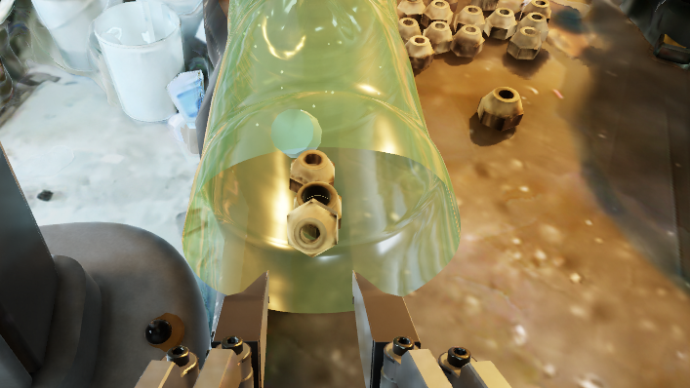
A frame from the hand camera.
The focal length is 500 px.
Seen from the camera, which is farther off, point (52,31) or point (513,126)?
Point (52,31).

Tell me the distance from the camera to the white bucket at (130,61). Use centimeters. A rough figure will do.
130 centimetres.

How far from the camera would you say point (81,350) is, in centimeters? A rough figure will do.
65 centimetres.

Please report the distance between the lens and point (54,244). Use centimeters. A rough figure will do.
84 centimetres.

Give me the range from the camera to point (116,78). Use centimeters. A rough figure will do.
137 centimetres.

Need the farther of point (257,317) and point (28,274) from the camera.
Point (28,274).

